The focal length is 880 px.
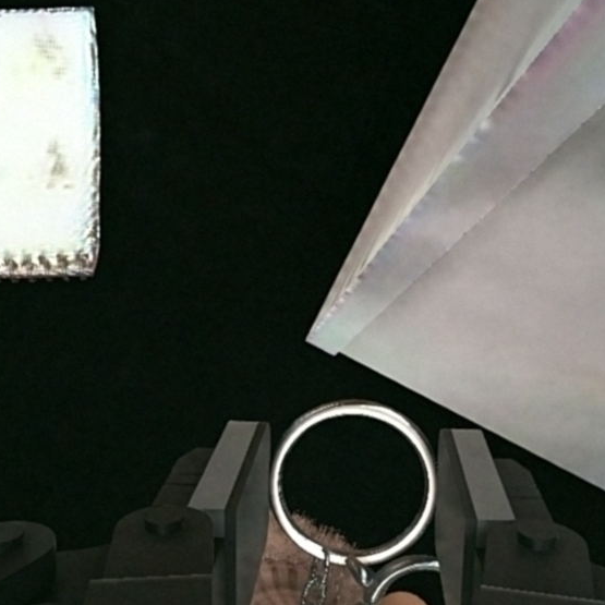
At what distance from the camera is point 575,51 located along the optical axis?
155mm

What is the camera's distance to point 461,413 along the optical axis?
0.428m

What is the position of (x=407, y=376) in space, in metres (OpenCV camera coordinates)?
(0.049, 0.035, 0.413)

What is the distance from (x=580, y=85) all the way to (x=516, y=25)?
6.5cm

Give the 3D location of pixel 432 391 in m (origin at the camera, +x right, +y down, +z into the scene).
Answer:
(0.062, 0.042, 0.417)

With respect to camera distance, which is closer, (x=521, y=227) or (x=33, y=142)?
(x=521, y=227)

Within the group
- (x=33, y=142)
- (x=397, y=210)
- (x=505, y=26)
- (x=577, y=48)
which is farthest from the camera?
(x=33, y=142)

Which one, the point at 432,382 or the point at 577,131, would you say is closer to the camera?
the point at 577,131

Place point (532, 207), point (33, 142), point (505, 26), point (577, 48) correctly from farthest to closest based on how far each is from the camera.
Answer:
1. point (33, 142)
2. point (505, 26)
3. point (532, 207)
4. point (577, 48)

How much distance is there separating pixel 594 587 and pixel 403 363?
290 mm

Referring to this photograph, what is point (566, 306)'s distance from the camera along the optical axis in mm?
261

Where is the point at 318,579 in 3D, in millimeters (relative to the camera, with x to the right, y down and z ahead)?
(3, 49, 156)

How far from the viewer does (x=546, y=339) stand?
11.47 inches

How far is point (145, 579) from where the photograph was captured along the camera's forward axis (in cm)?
8.9

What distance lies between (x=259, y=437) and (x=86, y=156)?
36.8cm

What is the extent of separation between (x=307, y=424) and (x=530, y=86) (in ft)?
0.258

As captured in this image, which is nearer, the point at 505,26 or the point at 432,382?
the point at 505,26

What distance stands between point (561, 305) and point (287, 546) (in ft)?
0.389

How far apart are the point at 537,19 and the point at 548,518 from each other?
0.111m

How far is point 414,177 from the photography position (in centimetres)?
28.9

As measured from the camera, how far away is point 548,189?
206 millimetres

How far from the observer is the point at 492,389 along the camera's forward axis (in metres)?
0.370

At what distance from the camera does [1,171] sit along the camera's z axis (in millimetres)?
471
